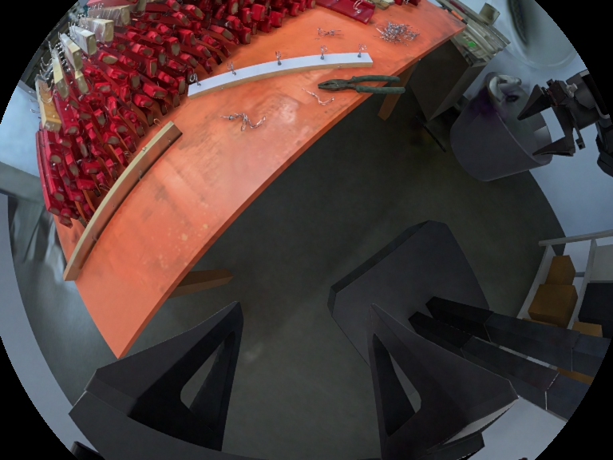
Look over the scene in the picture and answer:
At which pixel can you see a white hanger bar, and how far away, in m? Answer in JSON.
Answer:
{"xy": [320, 61], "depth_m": 0.350}

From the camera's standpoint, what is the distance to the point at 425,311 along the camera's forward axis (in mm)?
767

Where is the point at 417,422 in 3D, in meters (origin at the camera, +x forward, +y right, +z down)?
(0.042, 0.032, 0.056)

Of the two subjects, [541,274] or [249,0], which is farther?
[541,274]

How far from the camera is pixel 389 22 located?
1.260 ft

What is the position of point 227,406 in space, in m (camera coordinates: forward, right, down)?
(0.073, -0.035, 0.078)

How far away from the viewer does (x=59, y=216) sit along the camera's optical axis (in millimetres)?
247

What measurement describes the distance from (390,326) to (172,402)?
0.253 feet

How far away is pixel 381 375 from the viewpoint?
7.8cm

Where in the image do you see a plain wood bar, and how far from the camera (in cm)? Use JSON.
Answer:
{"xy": [78, 258], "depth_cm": 29.2}

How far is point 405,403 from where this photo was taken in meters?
0.067

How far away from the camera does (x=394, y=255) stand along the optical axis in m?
0.799

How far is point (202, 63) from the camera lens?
32.7 cm

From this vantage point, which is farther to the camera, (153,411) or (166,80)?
(166,80)

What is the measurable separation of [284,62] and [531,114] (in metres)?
0.464

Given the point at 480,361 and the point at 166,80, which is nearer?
the point at 166,80

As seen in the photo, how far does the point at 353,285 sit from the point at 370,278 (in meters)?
0.068

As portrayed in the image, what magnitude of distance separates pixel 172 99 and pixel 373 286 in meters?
0.828

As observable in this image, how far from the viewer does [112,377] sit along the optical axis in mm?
32
